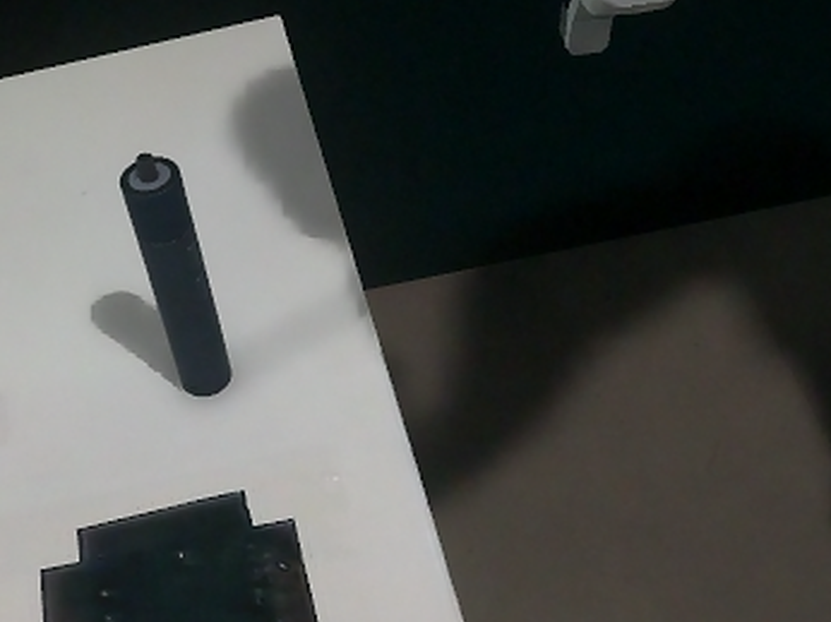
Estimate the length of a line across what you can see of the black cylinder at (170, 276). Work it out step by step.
True span ≈ 3.4 cm
Endpoints: (149, 282), (206, 267)
Span in pixels = √((206 − 149)² + (282 − 267)²) = 59 px
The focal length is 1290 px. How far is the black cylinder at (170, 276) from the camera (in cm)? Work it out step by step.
Distance from the camera = focal length × true span / span in pixels = 1290 × 3.4 / 59 = 74.3 cm
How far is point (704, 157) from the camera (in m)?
1.982
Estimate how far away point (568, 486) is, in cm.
163.3
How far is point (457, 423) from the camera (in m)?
1.724
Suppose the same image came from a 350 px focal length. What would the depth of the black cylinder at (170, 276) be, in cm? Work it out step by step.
Distance from the camera = focal length × true span / span in pixels = 350 × 3.4 / 59 = 20.2 cm
